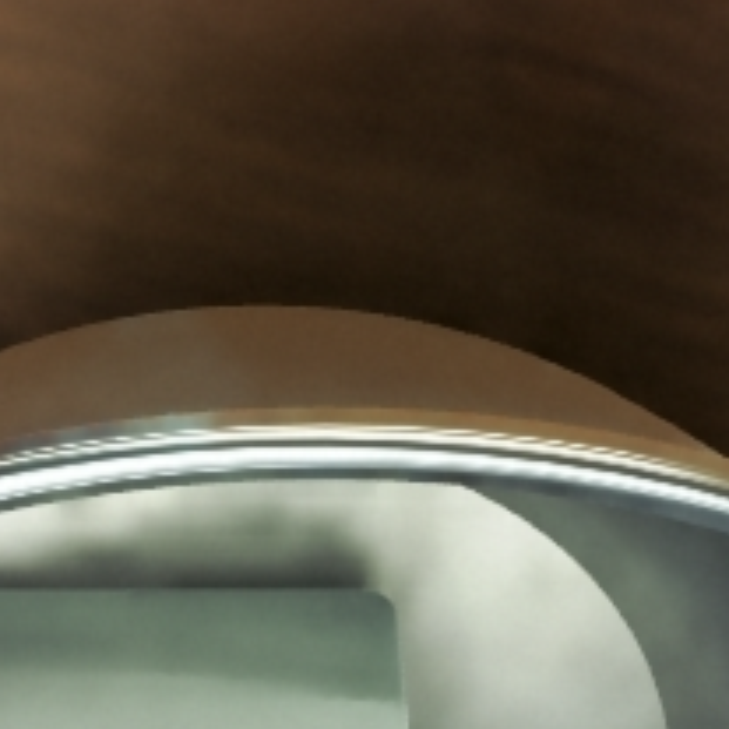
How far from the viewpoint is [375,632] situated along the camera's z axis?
11.6cm

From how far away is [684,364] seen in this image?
0.398 ft

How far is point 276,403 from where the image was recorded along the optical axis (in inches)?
3.05

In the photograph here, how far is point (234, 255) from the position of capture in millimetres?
114

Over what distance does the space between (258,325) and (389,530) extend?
0.096ft

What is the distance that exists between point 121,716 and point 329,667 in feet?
0.049

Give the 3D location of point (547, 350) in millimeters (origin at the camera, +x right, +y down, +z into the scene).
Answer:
(13, -1, 120)

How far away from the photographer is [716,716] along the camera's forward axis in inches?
5.21

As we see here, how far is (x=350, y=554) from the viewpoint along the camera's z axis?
4.82 inches

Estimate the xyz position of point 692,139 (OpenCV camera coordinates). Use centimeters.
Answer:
(2.2, -1.5, 11.5)

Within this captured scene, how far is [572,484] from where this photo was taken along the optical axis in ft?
0.217

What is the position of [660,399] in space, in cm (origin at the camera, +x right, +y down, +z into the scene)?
(2.1, 0.3, 12.2)

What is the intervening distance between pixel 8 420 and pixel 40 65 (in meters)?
0.035

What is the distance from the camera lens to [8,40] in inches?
4.20

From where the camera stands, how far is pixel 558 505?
0.123m
